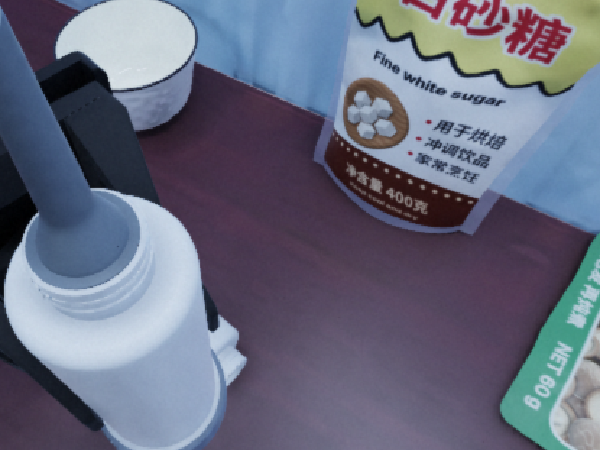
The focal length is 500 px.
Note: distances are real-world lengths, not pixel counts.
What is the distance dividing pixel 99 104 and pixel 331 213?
26.3 centimetres

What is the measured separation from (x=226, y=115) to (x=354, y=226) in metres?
0.15

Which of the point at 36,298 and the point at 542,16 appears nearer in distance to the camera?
the point at 36,298

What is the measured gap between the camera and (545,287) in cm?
38.7

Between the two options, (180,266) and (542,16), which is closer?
(180,266)

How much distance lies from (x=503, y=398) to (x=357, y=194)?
0.17 meters

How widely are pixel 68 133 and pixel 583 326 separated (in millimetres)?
345

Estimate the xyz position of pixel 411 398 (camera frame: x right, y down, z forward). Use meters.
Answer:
(0.067, 0.110, 0.331)

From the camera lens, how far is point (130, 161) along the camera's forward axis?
0.15m

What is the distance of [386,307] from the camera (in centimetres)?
36.4

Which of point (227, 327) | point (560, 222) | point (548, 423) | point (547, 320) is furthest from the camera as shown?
point (560, 222)

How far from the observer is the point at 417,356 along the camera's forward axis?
347 millimetres

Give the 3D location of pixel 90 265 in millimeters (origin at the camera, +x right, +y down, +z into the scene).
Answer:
(-39, 7, 87)

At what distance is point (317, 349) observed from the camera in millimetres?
341

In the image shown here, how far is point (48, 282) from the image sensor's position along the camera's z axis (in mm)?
86

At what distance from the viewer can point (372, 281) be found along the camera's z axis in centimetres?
37.3

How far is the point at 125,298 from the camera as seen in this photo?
9.5 centimetres
